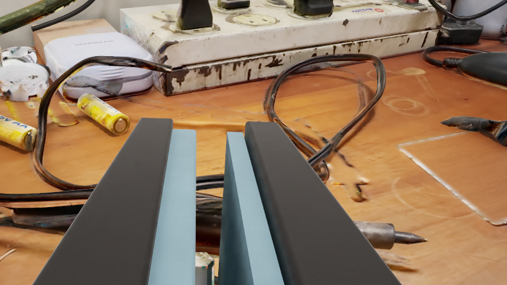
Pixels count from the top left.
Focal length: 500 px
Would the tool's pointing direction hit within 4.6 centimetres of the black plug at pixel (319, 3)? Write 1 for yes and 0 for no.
0
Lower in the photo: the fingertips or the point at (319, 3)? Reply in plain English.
In the photo, the fingertips appear lower than the point at (319, 3).
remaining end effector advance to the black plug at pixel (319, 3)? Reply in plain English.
37.6 centimetres.
